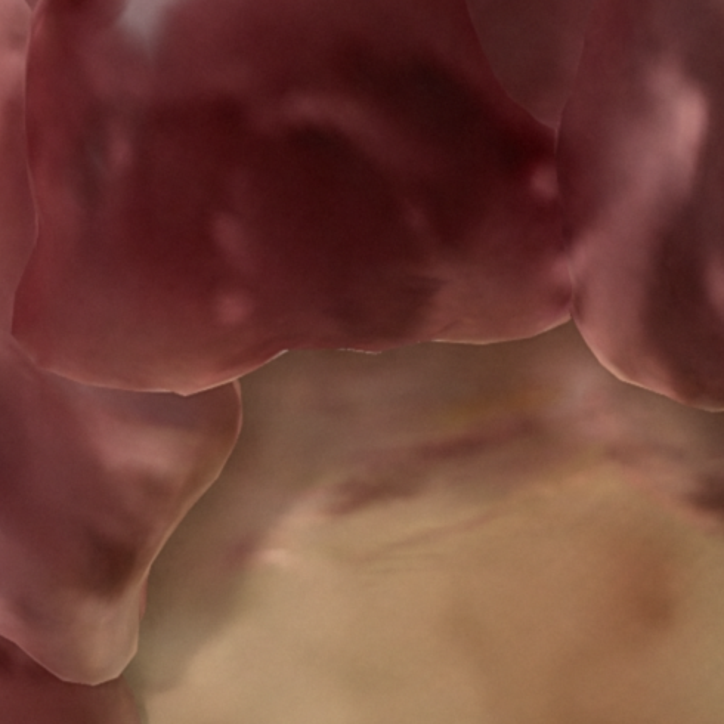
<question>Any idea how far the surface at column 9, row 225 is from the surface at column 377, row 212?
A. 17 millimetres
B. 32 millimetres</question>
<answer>B.</answer>
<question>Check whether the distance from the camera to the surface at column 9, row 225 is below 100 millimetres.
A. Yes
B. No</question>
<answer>B.</answer>
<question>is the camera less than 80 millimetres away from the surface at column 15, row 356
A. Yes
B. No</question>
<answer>B.</answer>
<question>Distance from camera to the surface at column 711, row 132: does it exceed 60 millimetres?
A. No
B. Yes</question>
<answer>B.</answer>
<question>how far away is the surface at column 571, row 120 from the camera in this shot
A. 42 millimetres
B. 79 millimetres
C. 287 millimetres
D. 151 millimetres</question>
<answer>D.</answer>
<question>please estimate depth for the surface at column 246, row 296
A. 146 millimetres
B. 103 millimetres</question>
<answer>A.</answer>
